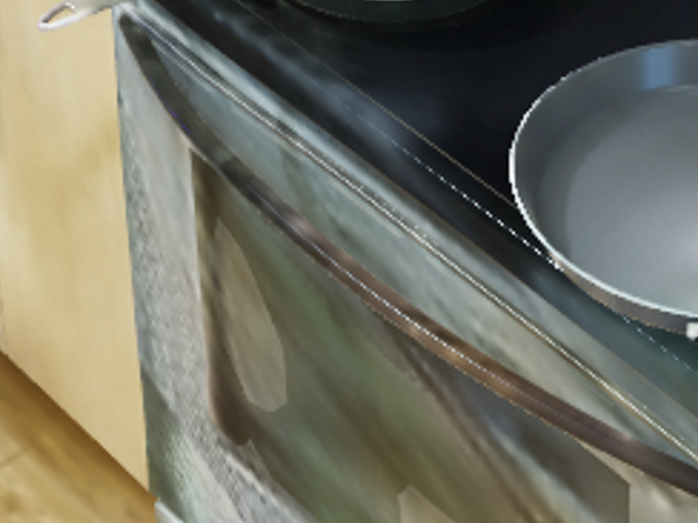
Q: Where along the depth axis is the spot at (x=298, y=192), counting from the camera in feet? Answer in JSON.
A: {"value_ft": 8.1}
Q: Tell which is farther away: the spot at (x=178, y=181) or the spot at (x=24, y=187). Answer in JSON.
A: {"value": "spot at (x=24, y=187)"}
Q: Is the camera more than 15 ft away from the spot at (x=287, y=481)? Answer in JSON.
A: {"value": false}
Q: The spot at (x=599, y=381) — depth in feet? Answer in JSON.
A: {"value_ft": 7.3}
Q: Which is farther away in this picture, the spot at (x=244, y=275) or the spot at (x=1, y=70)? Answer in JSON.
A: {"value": "spot at (x=1, y=70)"}
